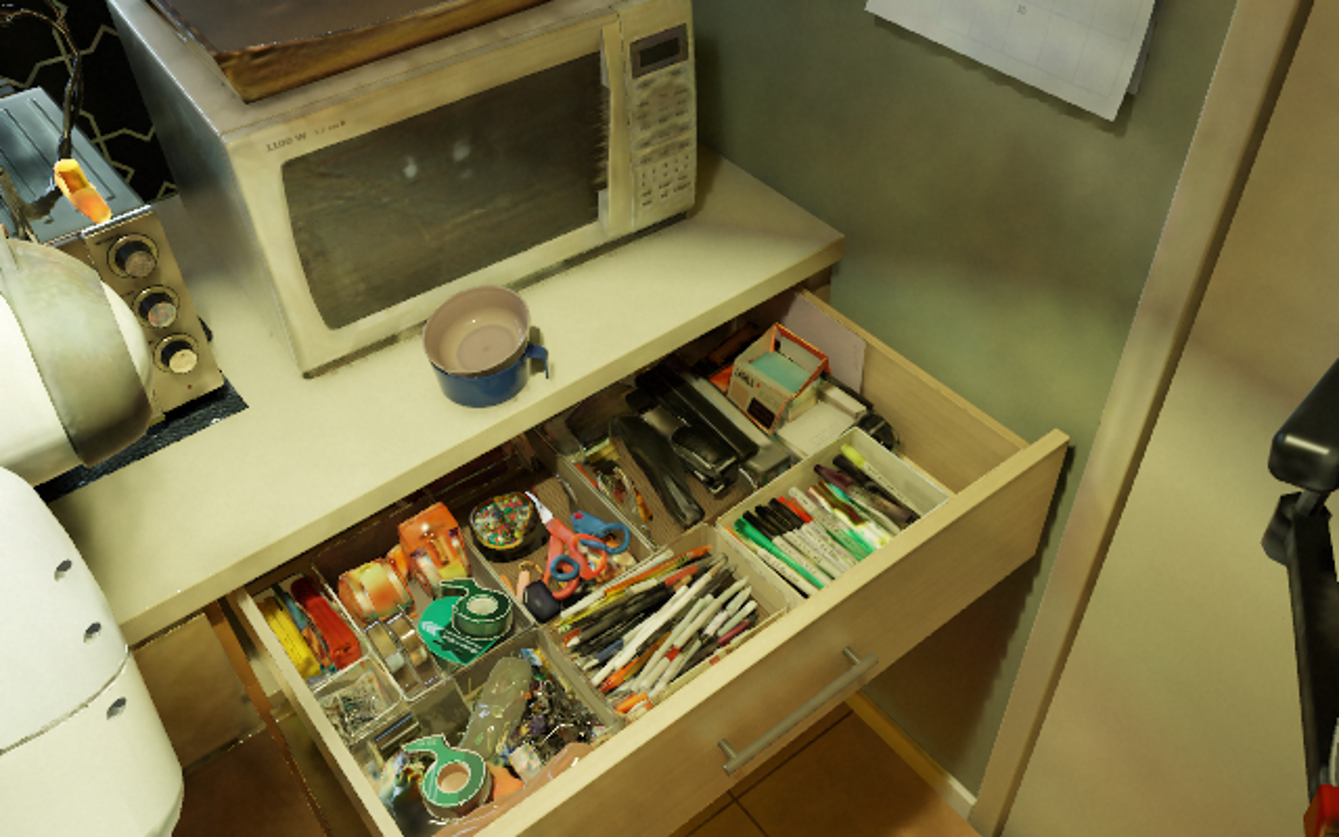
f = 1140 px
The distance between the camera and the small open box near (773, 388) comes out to 1.40 m.
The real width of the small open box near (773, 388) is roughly 0.11 m.
